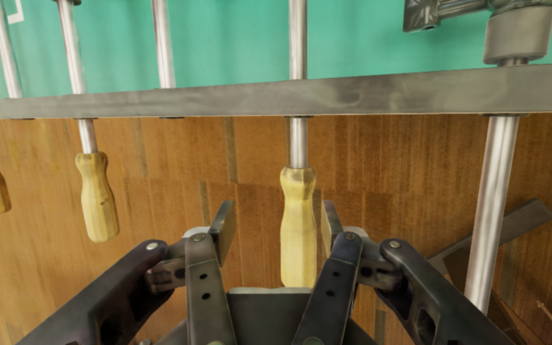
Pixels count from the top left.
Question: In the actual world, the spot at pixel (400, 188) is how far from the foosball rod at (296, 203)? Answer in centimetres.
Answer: 87.2cm

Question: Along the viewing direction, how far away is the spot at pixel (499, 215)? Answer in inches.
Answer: 6.7in

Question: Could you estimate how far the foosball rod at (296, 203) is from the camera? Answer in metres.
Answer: 0.229m

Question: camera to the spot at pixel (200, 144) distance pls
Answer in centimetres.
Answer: 130.9cm

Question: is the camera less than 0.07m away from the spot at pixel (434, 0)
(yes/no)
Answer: no

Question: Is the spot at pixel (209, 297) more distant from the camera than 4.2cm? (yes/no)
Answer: yes

